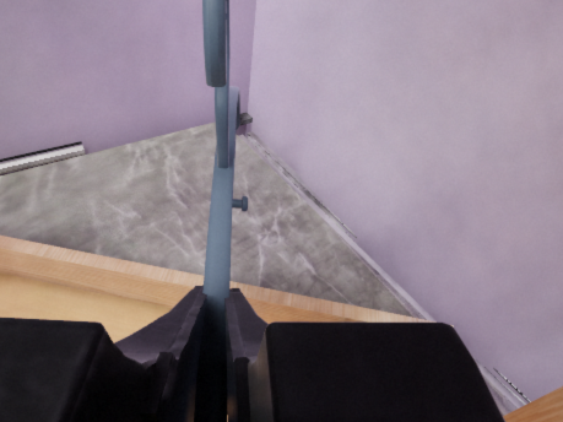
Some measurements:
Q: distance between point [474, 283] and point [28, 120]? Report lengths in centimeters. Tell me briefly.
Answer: Roughly 53 cm in a straight line.
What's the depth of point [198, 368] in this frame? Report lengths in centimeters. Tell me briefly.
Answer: Estimated at 12 cm.
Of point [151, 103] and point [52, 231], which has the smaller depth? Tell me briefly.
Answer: Closer: point [52, 231]
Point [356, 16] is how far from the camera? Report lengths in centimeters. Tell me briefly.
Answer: Roughly 36 cm.
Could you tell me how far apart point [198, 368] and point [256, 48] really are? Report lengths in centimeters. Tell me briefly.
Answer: 50 cm or so.
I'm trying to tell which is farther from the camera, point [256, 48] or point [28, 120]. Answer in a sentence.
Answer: Point [256, 48] lies farther out.
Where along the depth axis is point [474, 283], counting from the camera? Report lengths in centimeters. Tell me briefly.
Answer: Close to 35 cm.
